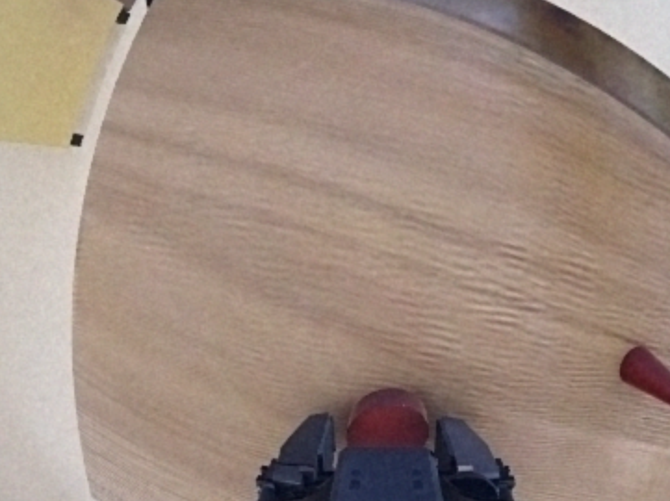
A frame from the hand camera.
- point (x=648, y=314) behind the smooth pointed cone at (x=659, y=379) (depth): 26 millimeters.
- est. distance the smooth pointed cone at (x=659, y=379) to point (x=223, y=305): 226 millimeters.
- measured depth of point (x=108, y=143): 179 millimeters.
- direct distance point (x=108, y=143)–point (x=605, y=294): 287 millimeters.
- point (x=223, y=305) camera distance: 176 millimeters.
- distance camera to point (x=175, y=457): 195 millimeters.
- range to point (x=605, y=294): 145 millimeters.
